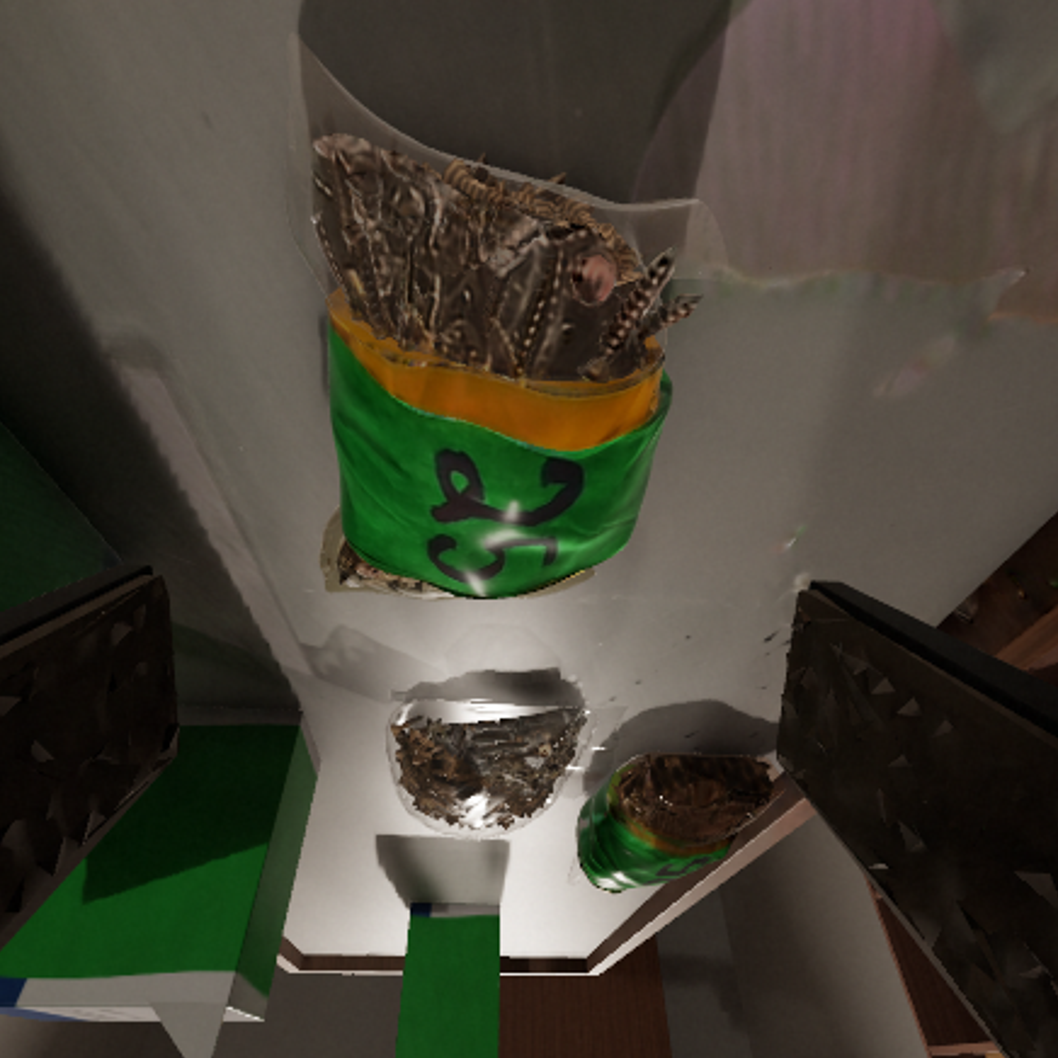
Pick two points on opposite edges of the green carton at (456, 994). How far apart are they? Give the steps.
Real span ≈ 9.0 cm
Edge pixels: (400, 994), (499, 994)
Apparent span = 499 − 400 = 99 px
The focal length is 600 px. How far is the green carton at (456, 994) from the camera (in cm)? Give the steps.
Distance from the camera = focal length × real span ÷ apparent span = 600 × 9.0 ÷ 99 = 54.5 cm
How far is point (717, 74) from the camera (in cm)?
10.8
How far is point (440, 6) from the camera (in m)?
0.101
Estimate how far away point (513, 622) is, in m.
0.235
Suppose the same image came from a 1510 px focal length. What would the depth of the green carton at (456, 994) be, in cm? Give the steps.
Distance from the camera = focal length × real span ÷ apparent span = 1510 × 9.0 ÷ 99 = 137.3 cm
